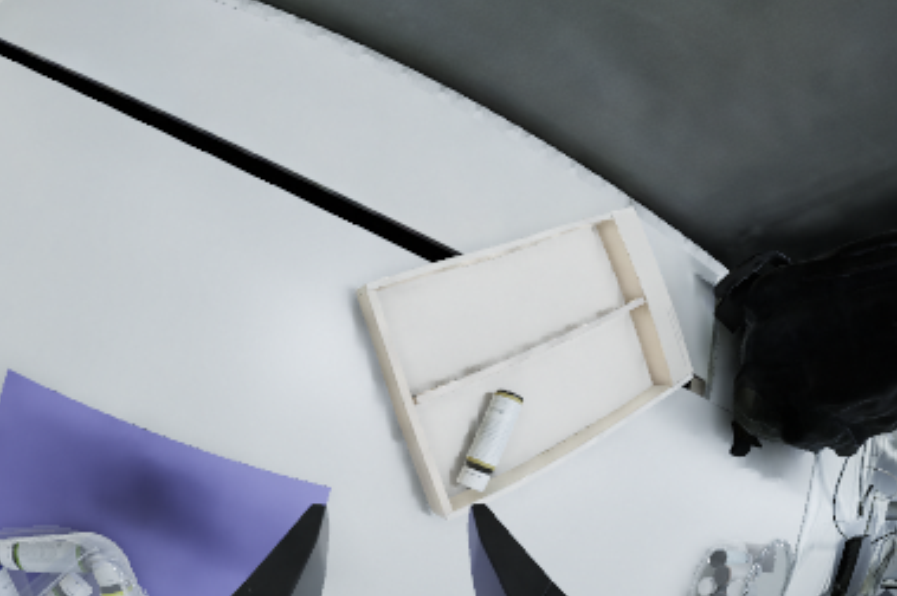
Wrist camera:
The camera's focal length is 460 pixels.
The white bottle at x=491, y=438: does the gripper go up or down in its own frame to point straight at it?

down

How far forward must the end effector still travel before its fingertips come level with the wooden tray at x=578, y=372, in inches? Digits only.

9.6

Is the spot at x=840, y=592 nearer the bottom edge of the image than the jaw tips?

yes

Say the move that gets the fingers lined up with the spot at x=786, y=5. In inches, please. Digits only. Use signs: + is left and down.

[-10.6, -8.3]

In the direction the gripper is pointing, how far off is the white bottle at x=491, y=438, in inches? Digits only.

6.9

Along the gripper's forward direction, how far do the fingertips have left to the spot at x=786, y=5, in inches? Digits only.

6.0

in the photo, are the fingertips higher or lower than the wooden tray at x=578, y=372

lower

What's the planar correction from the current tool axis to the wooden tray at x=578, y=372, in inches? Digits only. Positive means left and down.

[-6.3, 3.9]

